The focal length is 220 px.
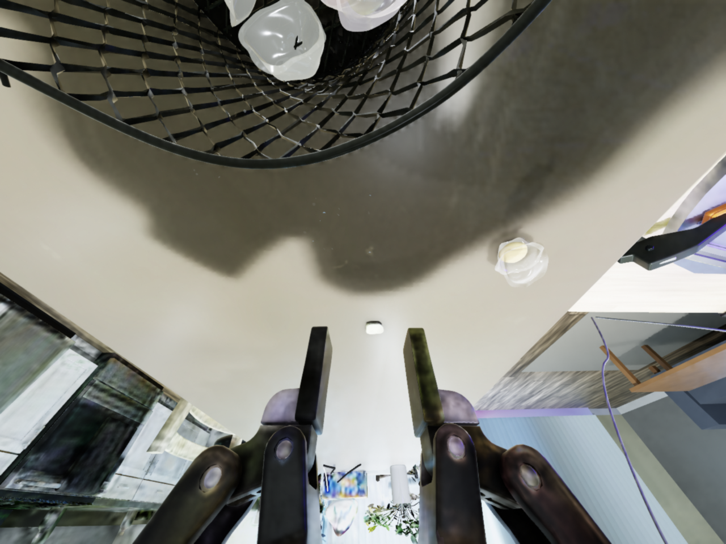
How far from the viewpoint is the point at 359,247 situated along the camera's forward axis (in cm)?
21.3

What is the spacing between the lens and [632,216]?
0.199 meters

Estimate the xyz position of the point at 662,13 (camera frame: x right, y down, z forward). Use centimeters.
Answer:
(16.1, -13.9, 11.8)

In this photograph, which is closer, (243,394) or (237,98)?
(237,98)

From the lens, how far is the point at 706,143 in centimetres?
16.1

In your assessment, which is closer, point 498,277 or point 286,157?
point 286,157

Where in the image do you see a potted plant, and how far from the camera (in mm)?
(416, 525), 952 mm

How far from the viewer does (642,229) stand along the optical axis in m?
0.208

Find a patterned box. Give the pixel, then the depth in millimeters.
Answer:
(351, 480), 1143 millimeters

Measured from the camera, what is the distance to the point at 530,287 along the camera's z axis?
0.258 metres

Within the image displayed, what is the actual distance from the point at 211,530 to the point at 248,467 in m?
0.024

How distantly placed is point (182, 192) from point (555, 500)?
0.837 feet

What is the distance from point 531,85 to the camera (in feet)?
0.446

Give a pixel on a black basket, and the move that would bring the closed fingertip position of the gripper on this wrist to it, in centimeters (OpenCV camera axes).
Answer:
[122, 124], offset (-6.8, -7.3, -4.8)

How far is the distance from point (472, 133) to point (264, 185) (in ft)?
0.514

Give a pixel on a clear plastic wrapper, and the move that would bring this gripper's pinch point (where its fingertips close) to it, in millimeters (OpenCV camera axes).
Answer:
(517, 260), offset (131, -42, 80)

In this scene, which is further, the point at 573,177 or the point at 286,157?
the point at 573,177

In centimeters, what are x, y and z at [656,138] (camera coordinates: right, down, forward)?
(21.1, -9.6, 15.8)

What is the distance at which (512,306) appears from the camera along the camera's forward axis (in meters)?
0.281

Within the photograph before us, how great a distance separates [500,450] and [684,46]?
0.242 m

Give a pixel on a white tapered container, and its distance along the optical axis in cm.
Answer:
[337,514], 106.8 cm

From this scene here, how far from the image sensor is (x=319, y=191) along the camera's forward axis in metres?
0.175
